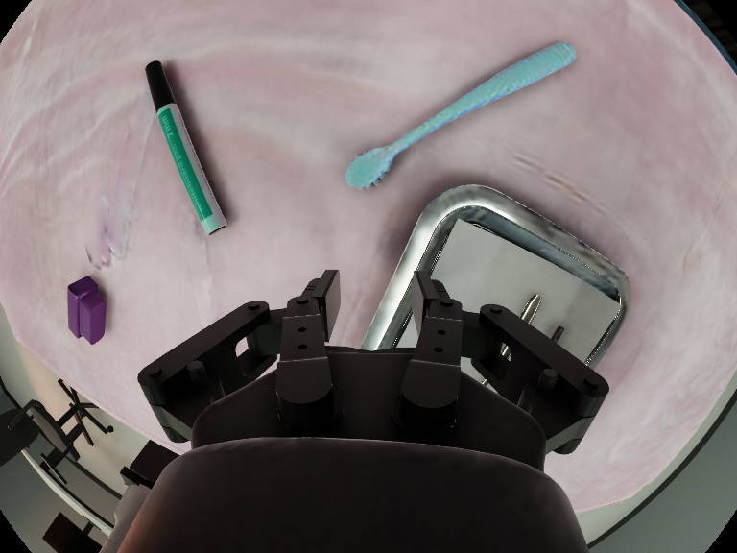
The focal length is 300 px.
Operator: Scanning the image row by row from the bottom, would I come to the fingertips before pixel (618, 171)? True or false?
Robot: True.
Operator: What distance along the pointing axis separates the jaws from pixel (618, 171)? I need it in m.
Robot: Around 0.039 metres forward.
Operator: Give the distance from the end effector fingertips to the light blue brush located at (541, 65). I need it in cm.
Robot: 17.2 centimetres, roughly.
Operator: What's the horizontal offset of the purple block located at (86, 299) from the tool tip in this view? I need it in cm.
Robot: I'd say 27.8 centimetres to the left.
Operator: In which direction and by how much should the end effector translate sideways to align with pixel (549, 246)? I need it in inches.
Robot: Should be 4.3 inches to the right.
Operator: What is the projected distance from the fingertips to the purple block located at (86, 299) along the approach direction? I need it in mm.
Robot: Around 25 millimetres forward.
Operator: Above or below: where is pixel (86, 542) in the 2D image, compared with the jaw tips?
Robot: In the 2D image, pixel (86, 542) is below the jaw tips.
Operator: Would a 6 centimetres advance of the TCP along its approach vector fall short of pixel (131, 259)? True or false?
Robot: false
